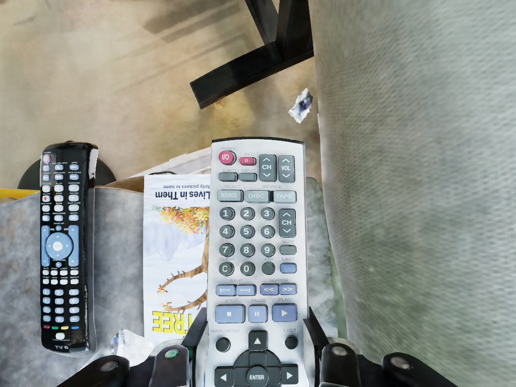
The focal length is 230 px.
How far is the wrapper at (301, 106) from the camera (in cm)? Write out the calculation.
Actual size ≈ 10.2 cm
Opposite edges: (294, 119), (310, 93)
Size in pixels = √((310 − 294)² + (119 − 93)²) = 31 px
Distance = focal length × actual size / size in pixels = 230 × 10.2 / 31 = 75.7 cm
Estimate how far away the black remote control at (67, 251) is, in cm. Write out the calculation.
Actual size ≈ 20.6 cm
Opposite edges: (67, 356), (69, 140)
Size in pixels = √((69 − 67)² + (356 − 140)²) = 216 px
Distance = focal length × actual size / size in pixels = 230 × 20.6 / 216 = 21.9 cm
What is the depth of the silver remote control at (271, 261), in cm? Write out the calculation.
Actual size ≈ 5.0 cm
Opposite edges: (207, 261), (307, 261)
Size in pixels = 307 − 207 = 100 px
Distance = focal length × actual size / size in pixels = 230 × 5.0 / 100 = 11.5 cm
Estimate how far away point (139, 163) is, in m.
0.81
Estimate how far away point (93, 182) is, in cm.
23.3
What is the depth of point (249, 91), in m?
0.81
